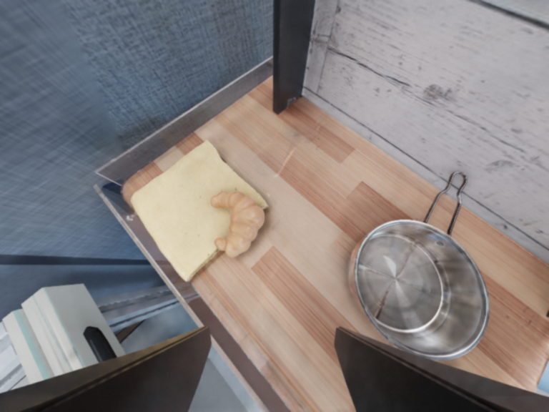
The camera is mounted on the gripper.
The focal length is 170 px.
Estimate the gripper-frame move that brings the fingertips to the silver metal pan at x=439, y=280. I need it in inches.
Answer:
The TCP reaches the silver metal pan at x=439, y=280 after a tool-frame translation of 5.9 inches to the right, 1.1 inches down and 2.7 inches forward.
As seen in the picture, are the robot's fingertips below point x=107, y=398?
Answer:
Nope.
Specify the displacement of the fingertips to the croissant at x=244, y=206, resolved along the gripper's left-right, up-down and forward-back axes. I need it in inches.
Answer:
1.0 inches to the left, 1.5 inches up and 3.5 inches forward to get there.
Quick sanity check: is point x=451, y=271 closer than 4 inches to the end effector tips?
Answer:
Nope
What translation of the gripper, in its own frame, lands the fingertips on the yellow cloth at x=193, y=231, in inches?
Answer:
Should be 3.1 inches to the left, 0.4 inches up and 3.6 inches forward.
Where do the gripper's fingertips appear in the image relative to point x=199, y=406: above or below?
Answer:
In the image, the gripper's fingertips are above point x=199, y=406.
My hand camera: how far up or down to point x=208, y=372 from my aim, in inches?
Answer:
Approximately 14.5 inches down.
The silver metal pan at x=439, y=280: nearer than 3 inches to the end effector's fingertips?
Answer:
Nope
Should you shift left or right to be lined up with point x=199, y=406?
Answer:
Hmm, left.
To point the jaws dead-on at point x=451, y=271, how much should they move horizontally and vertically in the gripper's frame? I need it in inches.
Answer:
The in-plane displacement from the gripper axis to point x=451, y=271 amounts to 6.1 inches to the right and 0.6 inches down.
